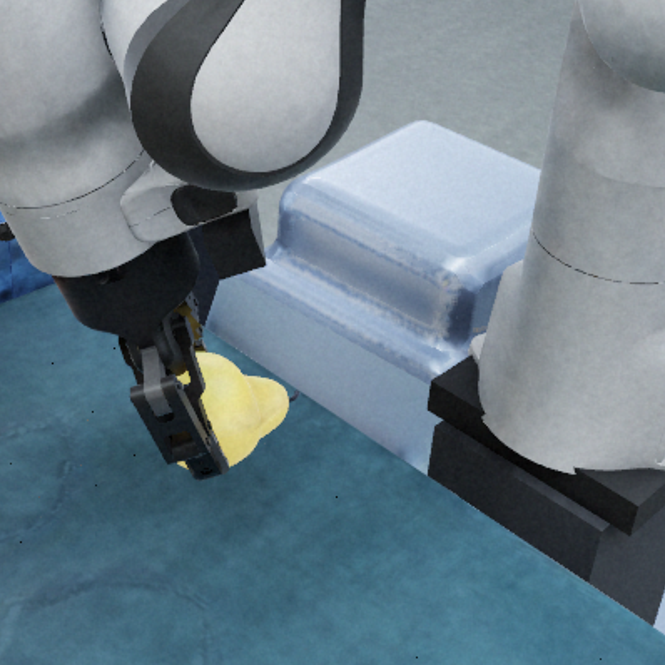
(1) Please tell me the depth of point (279, 538) as seen from the camera.
Solution: 81.5 cm.
(2) 30 cm — is point (29, 664) closer than that to the camera?
Solution: No.
(3) Along the viewing direction, how far away is point (662, 239)?
Solution: 76.7 cm.
(4) What distance separates point (492, 340) from the camera?
Solution: 90.0 cm.
